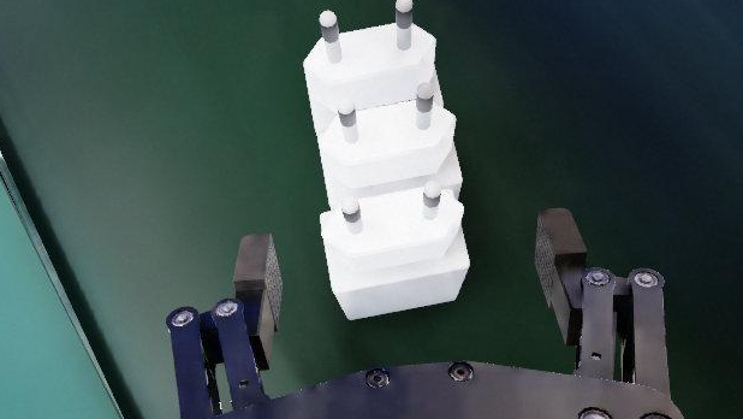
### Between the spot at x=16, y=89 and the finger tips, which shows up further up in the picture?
The spot at x=16, y=89.

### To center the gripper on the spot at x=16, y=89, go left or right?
Left.

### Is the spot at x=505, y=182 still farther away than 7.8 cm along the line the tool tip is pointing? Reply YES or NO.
NO.

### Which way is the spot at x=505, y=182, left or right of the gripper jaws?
Right.

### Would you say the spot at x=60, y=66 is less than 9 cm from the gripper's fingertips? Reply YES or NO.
NO.

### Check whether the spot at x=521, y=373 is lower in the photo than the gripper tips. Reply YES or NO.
YES.

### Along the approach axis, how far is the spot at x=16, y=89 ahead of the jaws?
9.9 cm.

